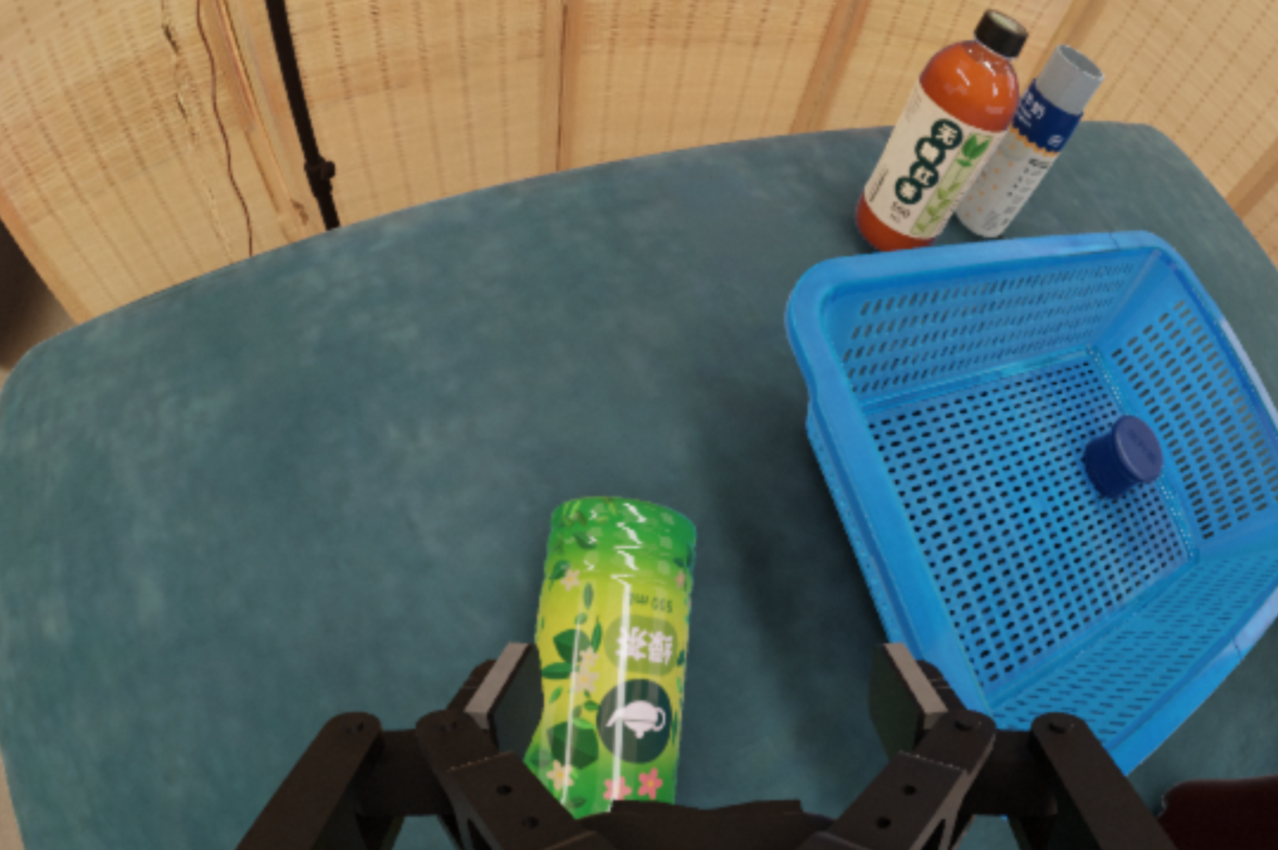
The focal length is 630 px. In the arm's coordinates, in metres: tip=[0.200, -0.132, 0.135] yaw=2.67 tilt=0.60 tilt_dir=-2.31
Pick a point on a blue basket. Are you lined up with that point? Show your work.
Blue basket: at (1205, 592)
Spot straight below the gripper: (665, 685)
Gap right in the picture ≈ 0.342 m
Gap up in the picture ≈ 0.021 m
Picture right, in the arm's axes = (cos(yaw), sin(yaw)) = (cos(2.67), sin(2.67)) = (-0.891, 0.454)
Picture up, in the arm's axes = (-sin(yaw), cos(yaw)) = (-0.454, -0.891)
Move = gap right × picture right + gap up × picture up = 0.342 × (-0.891, 0.454) + 0.021 × (-0.454, -0.891) = (-0.314, 0.137) m
Target = tip + move = (0.200, -0.132) + (-0.314, 0.137) = (-0.114, 0.005) m
Length of the move = √((-0.314)² + 0.137²) = 0.343 m
Lined up (within 0.02 m)? 0.343 ≥ 0.02, so no
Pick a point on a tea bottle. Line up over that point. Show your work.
Tea bottle: at (960, 89)
Spot straight below the gripper: (665, 685)
Gap right in the picture ≈ 0.152 m
Gap up in the picture ≈ 0.300 m
Picture right, in the arm's axes = (cos(yaw), sin(yaw)) = (cos(2.67), sin(2.67)) = (-0.891, 0.454)
Picture up, in the arm's axes = (-sin(yaw), cos(yaw)) = (-0.454, -0.891)
Move = gap right × picture right + gap up × picture up = 0.152 × (-0.891, 0.454) + 0.300 × (-0.454, -0.891) = (-0.272, -0.198) m
Target = tip + move = (0.200, -0.132) + (-0.272, -0.198) = (-0.072, -0.330) m
Length of the move = √((-0.272)² + (-0.198)²) = 0.336 m
Lined up already (within 0.02 m)? 0.336 ≥ 0.02, so no
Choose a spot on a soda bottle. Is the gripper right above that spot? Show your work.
Soda bottle: at (1207, 808)
Spot straight below the gripper: (665, 685)
Gap right in the picture ≈ 0.314 m
Gap up in the picture ≈ -0.115 m
Picture right, in the arm's axes = (cos(yaw), sin(yaw)) = (cos(2.67), sin(2.67)) = (-0.891, 0.454)
Picture up, in the arm's axes = (-sin(yaw), cos(yaw)) = (-0.454, -0.891)
Move = gap right × picture right + gap up × picture up = 0.314 × (-0.891, 0.454) + (-0.115) × (-0.454, -0.891) = (-0.228, 0.245) m
Target = tip + move = (0.200, -0.132) + (-0.228, 0.245) = (-0.028, 0.113) m
Length of the move = √((-0.228)² + 0.245²) = 0.335 m
Lined up (within 0.02 m)? 0.335 ≥ 0.02, so no
